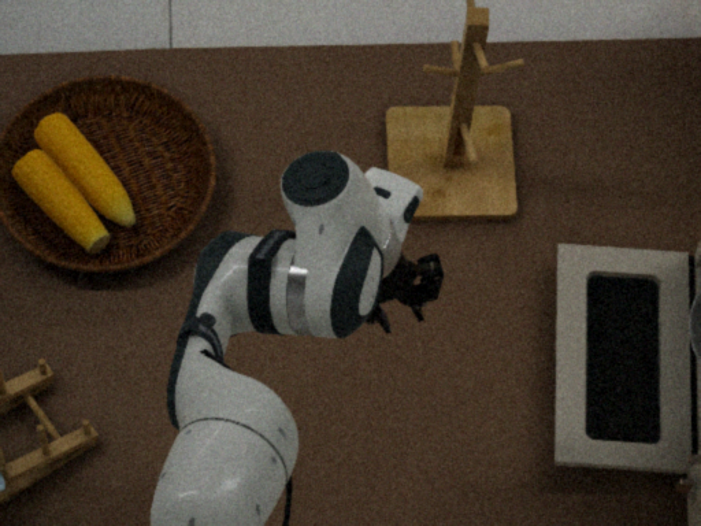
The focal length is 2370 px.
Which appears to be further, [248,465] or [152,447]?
[152,447]

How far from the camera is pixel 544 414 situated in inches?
113.01

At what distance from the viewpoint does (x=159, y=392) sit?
9.393ft

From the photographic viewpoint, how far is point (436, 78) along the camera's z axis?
10.128 ft

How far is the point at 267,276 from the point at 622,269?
0.712 metres

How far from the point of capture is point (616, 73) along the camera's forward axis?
10.173ft

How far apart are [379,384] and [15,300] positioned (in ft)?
1.512

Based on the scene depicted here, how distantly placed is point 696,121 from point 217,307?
96.6 cm

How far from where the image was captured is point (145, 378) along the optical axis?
287.1 cm

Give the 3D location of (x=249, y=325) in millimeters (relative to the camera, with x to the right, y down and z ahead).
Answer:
(-101, 62, 2371)

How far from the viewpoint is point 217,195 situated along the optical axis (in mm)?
2992

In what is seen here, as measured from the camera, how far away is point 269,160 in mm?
3019

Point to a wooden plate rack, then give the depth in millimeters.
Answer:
(74, 443), 2798 millimeters

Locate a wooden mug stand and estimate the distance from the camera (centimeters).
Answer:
(453,184), 299.9 centimeters

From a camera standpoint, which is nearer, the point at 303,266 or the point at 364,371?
the point at 303,266

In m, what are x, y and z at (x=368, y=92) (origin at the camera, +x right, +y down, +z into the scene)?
(0.024, -0.221, 3.073)

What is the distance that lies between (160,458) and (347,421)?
0.228 m

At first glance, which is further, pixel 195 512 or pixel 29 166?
pixel 29 166

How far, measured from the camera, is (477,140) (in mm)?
3031
